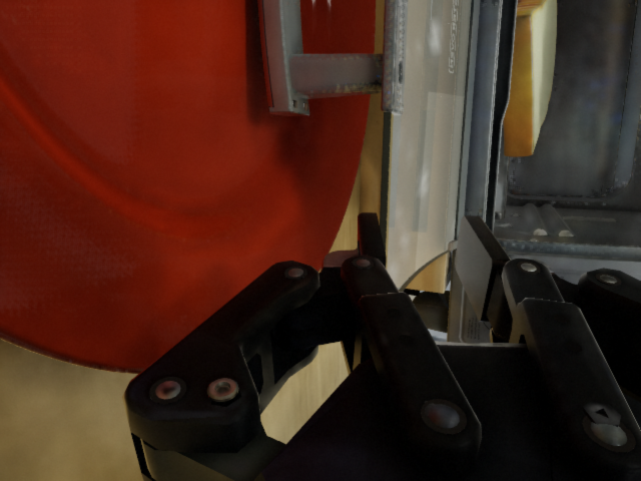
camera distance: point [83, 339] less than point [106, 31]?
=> yes
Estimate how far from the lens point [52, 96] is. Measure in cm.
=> It's about 10.4 centimetres away.
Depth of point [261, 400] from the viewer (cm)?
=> The camera is 10.9 centimetres from point [261, 400].
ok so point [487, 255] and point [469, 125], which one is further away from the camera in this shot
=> Farther: point [469, 125]
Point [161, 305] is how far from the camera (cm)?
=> The depth is 11.8 centimetres.
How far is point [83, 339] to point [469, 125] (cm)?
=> Roughly 27.7 centimetres.
